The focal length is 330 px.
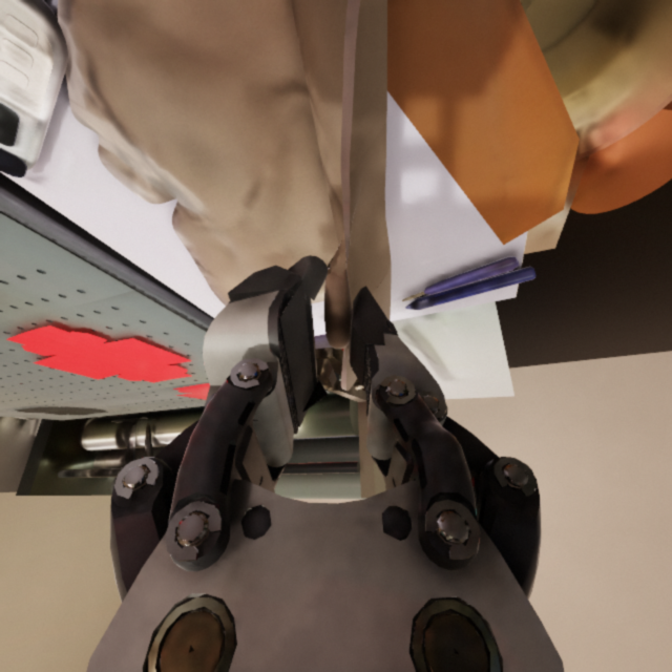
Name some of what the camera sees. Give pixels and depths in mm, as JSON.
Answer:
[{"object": "flat red sheet", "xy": [118, 354], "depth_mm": 422}]

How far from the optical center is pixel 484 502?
74mm

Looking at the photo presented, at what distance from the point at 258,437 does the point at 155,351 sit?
37.3 cm

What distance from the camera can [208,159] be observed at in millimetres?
167

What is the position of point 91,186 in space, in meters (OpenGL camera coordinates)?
(-0.141, 0.086, -0.191)

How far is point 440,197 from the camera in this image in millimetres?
199

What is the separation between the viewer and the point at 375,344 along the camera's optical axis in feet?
0.34

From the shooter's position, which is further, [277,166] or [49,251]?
[49,251]

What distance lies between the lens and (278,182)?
180 mm

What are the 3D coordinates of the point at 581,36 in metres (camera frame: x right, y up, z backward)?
(0.527, 0.645, -0.714)

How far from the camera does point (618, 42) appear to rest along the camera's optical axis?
645 mm

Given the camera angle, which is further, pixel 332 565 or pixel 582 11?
pixel 582 11

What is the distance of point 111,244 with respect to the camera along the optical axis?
0.24m

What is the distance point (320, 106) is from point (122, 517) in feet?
0.50

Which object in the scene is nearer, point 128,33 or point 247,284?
point 247,284

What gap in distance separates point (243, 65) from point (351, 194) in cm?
8.3

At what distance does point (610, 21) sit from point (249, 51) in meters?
0.94

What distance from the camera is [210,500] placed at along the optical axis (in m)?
0.06
